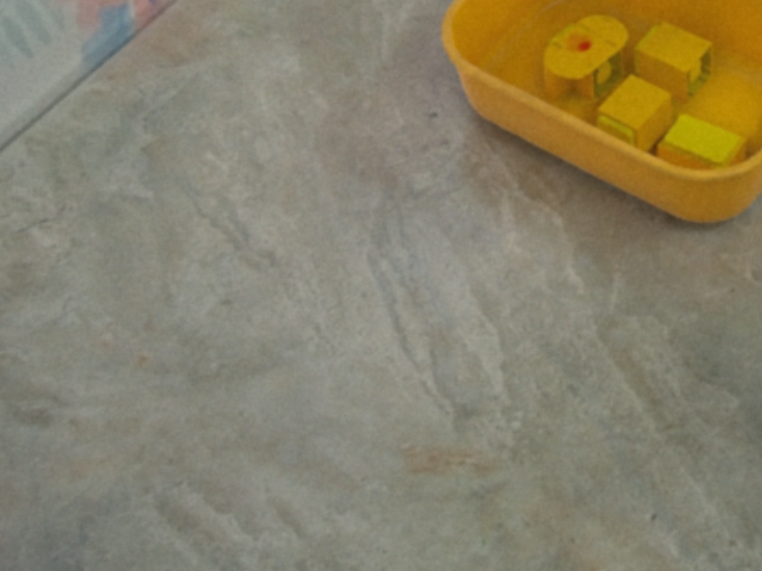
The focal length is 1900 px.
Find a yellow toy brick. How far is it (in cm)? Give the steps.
Location: (599, 58)
Edges: (586, 17), (586, 106)
Apparent span = 106 - 17 = 89 px
True span ~ 6.1 cm
Distance from the camera = focal length * true span / apparent span = 1900 * 6.1 / 89 = 130.2 cm
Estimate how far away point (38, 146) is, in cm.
130.1
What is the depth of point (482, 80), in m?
1.22
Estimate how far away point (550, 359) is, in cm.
114.7
